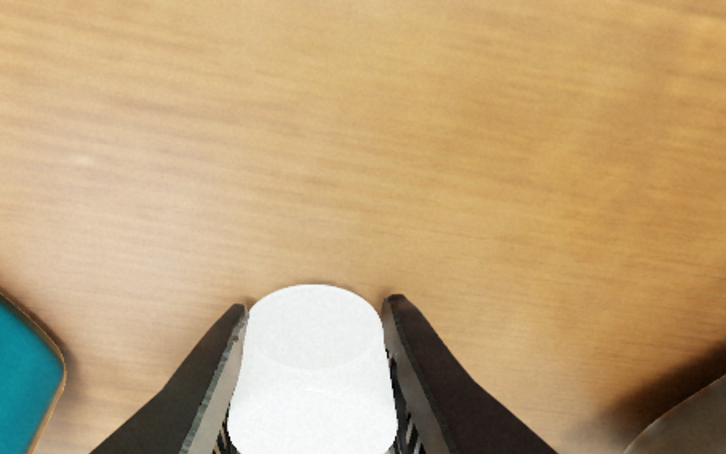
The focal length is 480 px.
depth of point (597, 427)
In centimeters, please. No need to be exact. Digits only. 17
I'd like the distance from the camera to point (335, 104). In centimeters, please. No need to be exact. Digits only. 9
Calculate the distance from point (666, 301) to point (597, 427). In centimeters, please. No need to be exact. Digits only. 6
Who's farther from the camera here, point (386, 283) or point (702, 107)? point (386, 283)
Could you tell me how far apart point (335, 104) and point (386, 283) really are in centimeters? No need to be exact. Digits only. 5
